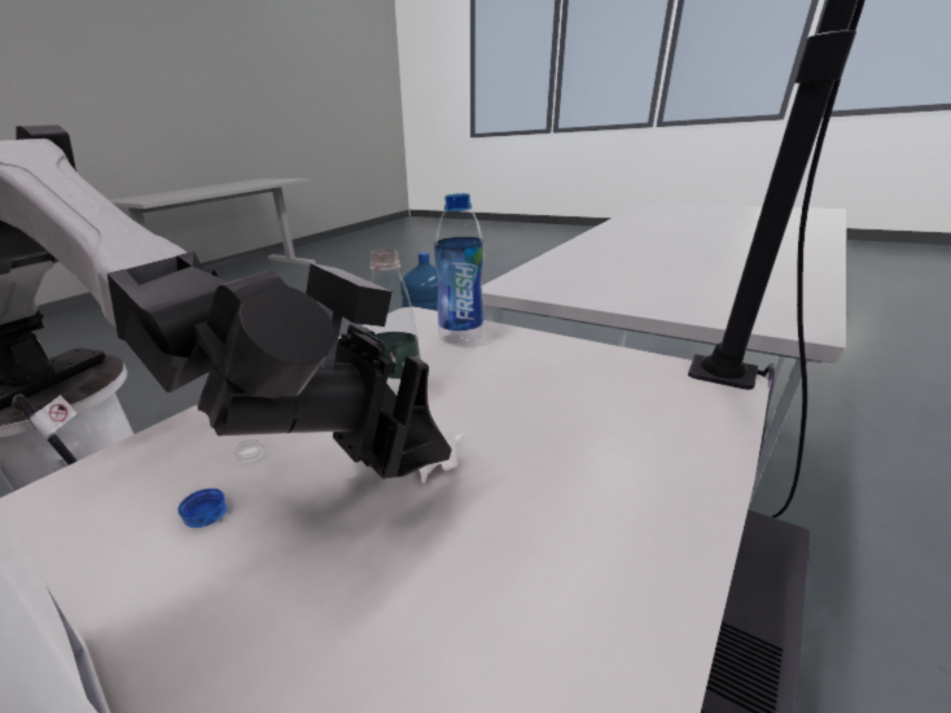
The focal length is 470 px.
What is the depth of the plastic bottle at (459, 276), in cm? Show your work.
True span ≈ 21.2 cm
Endpoints: (459, 193), (459, 345)
Span in pixels = 345 − 193 = 152 px
Depth = focal length × true span / span in pixels = 470 × 21.2 / 152 = 65.6 cm
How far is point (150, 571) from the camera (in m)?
0.380
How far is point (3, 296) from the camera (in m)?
0.518
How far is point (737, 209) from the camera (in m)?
1.528
